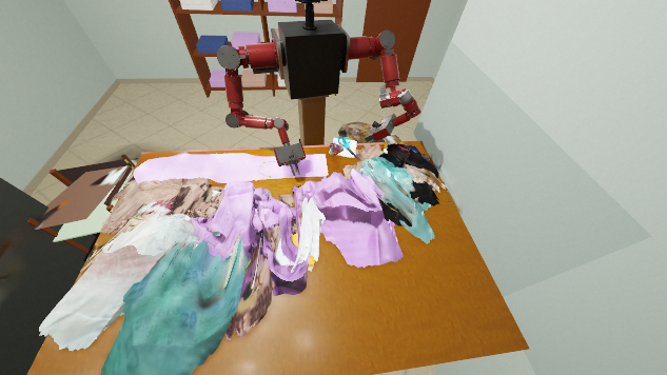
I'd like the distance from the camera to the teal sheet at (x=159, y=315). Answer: 0.787 m
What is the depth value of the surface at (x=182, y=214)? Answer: 1.040 m
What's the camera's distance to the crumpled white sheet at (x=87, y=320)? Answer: 0.806 m
